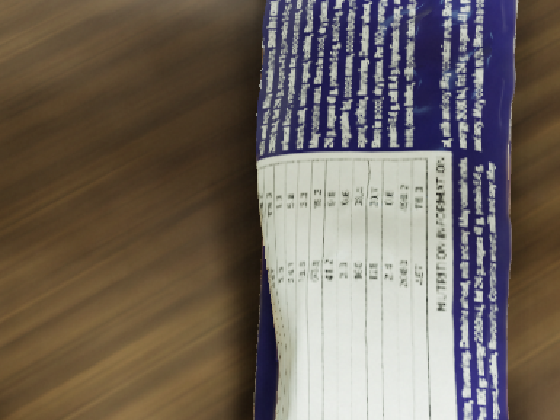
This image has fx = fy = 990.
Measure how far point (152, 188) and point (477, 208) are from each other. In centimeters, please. 4.4 centimeters.
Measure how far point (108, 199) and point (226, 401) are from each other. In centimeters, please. 3.0 centimeters.
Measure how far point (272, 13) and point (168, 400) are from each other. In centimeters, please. 4.8 centimeters.
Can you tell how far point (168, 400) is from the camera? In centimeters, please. 11.8 centimeters.
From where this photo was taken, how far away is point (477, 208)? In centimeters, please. 10.5 centimeters.
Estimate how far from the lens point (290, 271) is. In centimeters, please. 10.6 centimeters.
